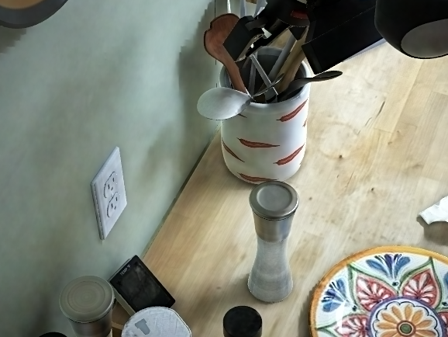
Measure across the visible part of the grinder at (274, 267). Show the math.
True span ≈ 5.4 cm
Edges: (252, 266), (290, 269)
Span in the image = √((290 - 252)² + (269 - 266)²) = 38 px
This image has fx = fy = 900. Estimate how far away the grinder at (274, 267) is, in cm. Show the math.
Distance from the camera = focal length · true span / span in the image = 900 · 5.4 / 38 = 127.9 cm
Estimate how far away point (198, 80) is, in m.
1.382
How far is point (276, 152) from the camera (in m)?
1.381
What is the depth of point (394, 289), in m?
1.286
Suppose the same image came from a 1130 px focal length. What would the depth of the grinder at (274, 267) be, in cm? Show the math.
Distance from the camera = focal length · true span / span in the image = 1130 · 5.4 / 38 = 160.6 cm
